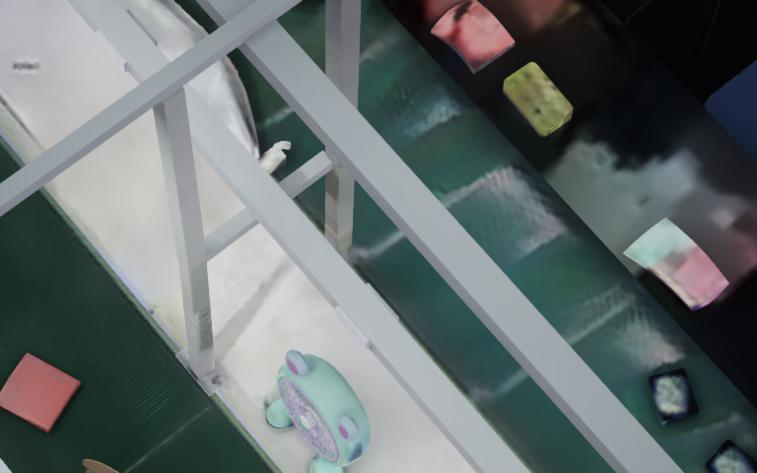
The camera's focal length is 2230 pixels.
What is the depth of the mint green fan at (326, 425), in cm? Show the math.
True size ≈ 23.5 cm
Edges: (279, 368), (355, 460)
Size in the image = √((355 − 279)² + (460 − 368)²) = 119 px
Distance = focal length × true size ÷ size in the image = 2230 × 23.5 ÷ 119 = 440.4 cm
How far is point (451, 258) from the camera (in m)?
3.255
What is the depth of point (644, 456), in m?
3.149
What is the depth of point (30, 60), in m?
4.810
